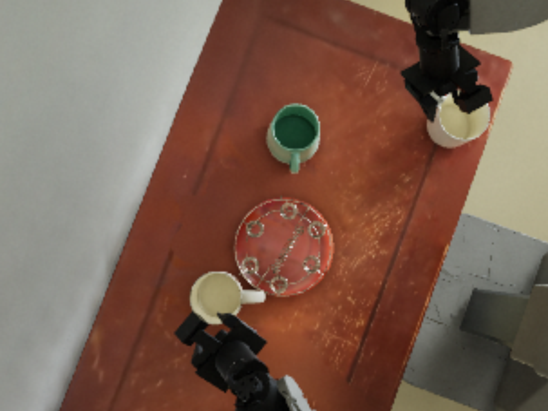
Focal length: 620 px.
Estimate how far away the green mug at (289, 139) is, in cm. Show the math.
Real size ≈ 10.7 cm
Edge pixels: (274, 155), (315, 114)
Apparent size = √((315 - 274)² + (155 - 114)²) = 58 px
Depth = focal length · real size / apparent size = 620 · 10.7 / 58 = 114.4 cm
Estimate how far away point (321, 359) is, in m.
1.155
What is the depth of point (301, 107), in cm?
108.9
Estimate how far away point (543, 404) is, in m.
1.550
